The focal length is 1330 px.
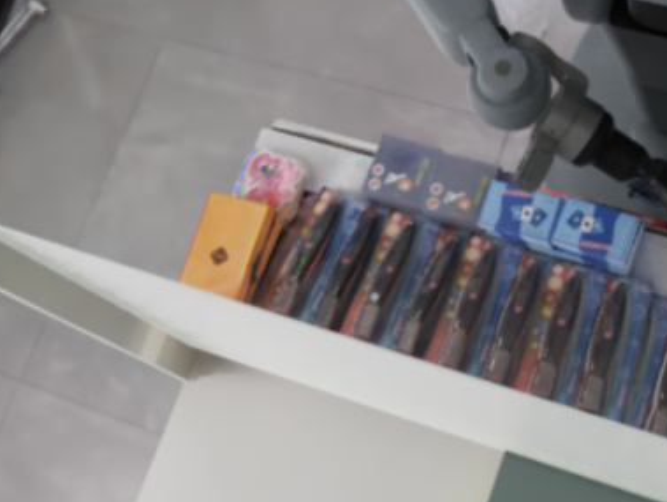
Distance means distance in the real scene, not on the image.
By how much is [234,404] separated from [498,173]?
18.20 inches

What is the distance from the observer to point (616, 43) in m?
1.694

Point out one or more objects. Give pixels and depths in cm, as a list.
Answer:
- tool pack (451, 254): 164.2 cm
- orange box (229, 231): 171.2 cm

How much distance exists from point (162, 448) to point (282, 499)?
186 mm

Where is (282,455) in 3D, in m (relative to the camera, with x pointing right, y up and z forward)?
(-0.066, -0.263, 1.714)

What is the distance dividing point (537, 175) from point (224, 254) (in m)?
0.450

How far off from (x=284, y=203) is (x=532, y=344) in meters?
0.388

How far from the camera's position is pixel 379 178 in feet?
5.525

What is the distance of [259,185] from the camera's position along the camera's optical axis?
1.772 metres

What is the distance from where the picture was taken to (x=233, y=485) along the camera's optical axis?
1.724m

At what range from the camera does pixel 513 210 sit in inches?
63.12

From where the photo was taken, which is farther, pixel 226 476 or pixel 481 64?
pixel 226 476

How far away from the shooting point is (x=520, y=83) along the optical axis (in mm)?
1431

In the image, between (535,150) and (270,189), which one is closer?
(535,150)

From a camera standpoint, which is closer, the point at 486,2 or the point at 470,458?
the point at 486,2

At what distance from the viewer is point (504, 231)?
1.605 m

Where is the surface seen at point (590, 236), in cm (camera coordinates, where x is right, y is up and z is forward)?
(30.5, 1.7, 156.6)

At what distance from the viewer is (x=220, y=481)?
1.731 meters
